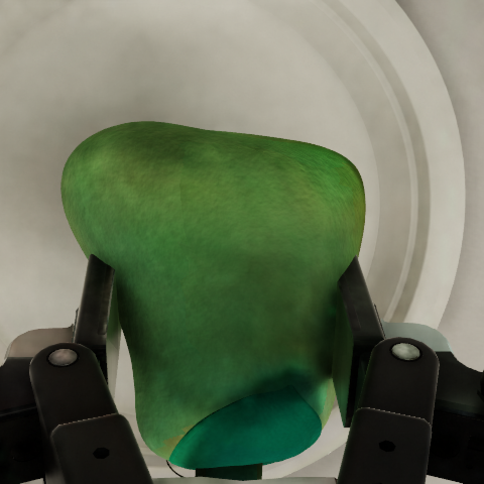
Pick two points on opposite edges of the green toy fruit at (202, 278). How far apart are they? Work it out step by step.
Physical size: about 7.4 cm
Edges: (176, 473), (222, 131)
Size in the image = sqrt((222 - 176)^2 + (473 - 131)^2) = 345 px
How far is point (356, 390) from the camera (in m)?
0.17
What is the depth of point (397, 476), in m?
0.12
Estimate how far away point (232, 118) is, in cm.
26.8
